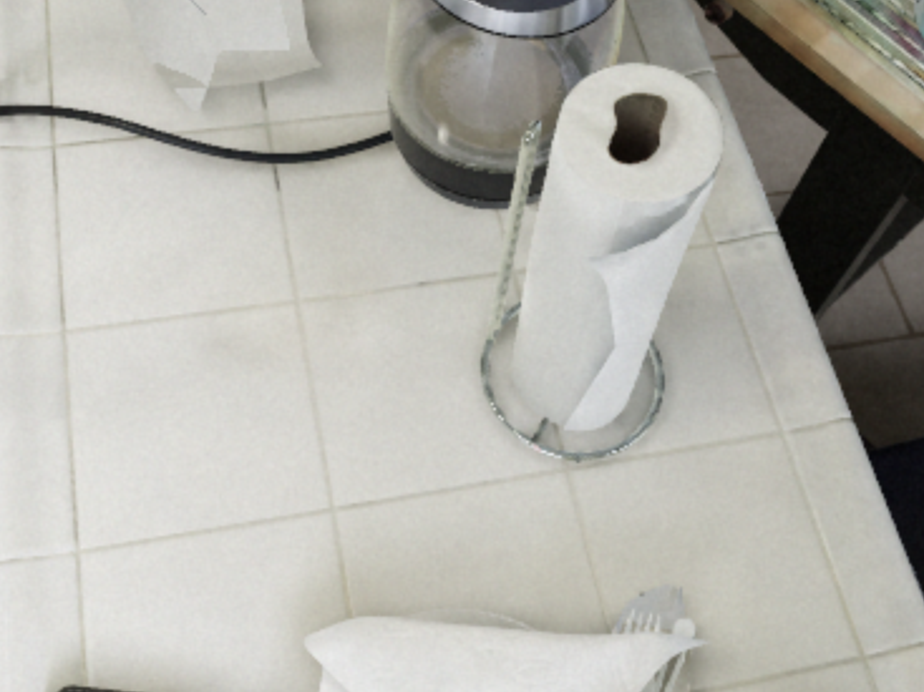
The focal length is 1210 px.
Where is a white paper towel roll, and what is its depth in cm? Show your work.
Pixel: (582, 267)
Endpoints: (536, 217), (677, 273)
Apparent span = sqrt((677 - 536)^2 + (273 - 217)^2) = 152 px
True span: about 8.3 cm
Depth = focal length * true span / apparent span = 1210 * 8.3 / 152 = 66.1 cm
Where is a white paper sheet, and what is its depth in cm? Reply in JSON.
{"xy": [235, 23], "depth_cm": 87.7}
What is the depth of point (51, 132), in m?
0.889
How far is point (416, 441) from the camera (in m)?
0.797
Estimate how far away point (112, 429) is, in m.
0.778
